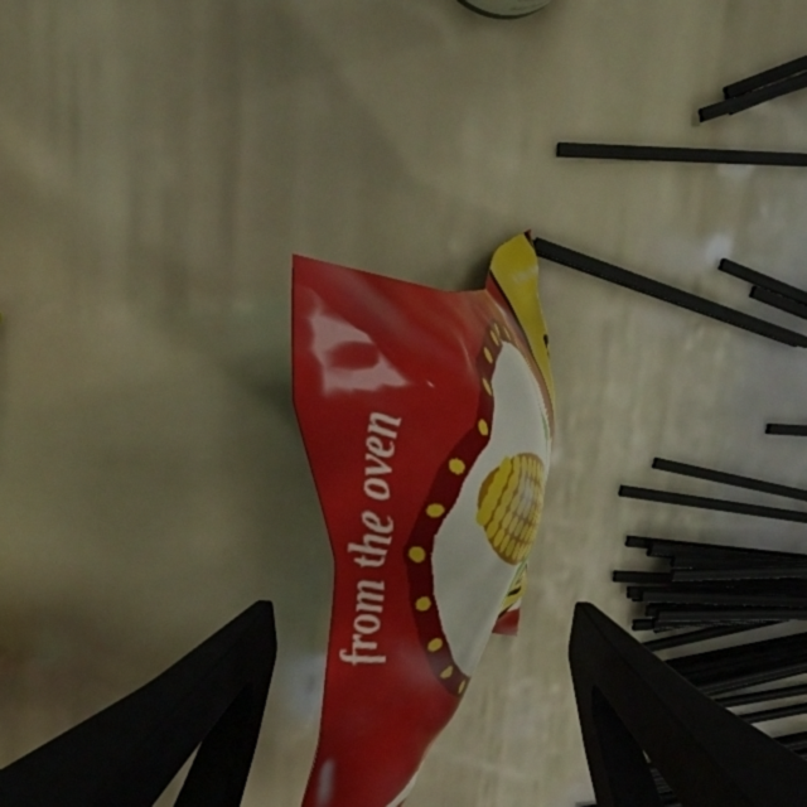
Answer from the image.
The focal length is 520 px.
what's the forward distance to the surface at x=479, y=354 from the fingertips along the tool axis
0.2 inches.
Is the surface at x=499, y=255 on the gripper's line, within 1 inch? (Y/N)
N.
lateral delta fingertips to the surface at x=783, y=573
5.7 inches right.
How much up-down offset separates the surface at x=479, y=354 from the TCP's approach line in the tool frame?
2.2 inches up.
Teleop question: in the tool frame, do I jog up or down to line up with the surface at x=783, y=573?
Down.
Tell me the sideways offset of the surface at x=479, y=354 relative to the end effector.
0.4 inches right.
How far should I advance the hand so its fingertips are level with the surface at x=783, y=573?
3.8 inches.
